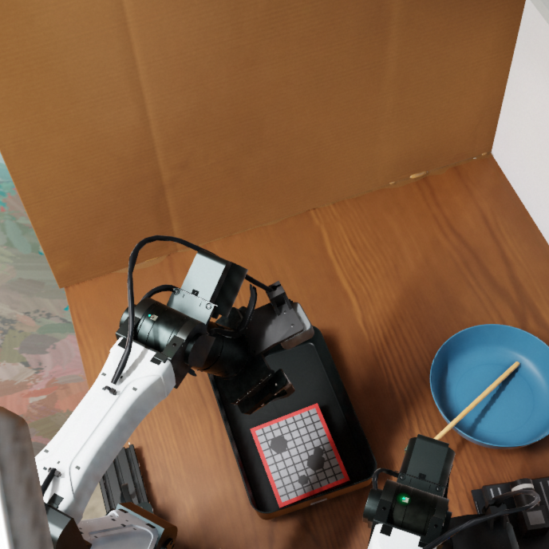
Q1. camera to the wooden chopstick at (458, 419) distance pls
Give it in feet. Leave out the unit.
A1. 4.3

Q2. From this vantage point, how far off is the surface at (148, 155)? Give it in feet. Leave out the unit.
A2. 4.4

Q3. How far into the scene is the surface at (443, 112), counting from the camera? Give it in feet. Leave out the unit.
A3. 5.0

Q4. The red-edged grid tile at (304, 443) is how far from the wooden chopstick at (458, 419)? Give it in feet. Leave out the unit.
A4. 0.7

Q5. Estimate the distance from the camera to the red-edged grid tile at (304, 443). Give it in feet. Leave out the unit.
A5. 4.3

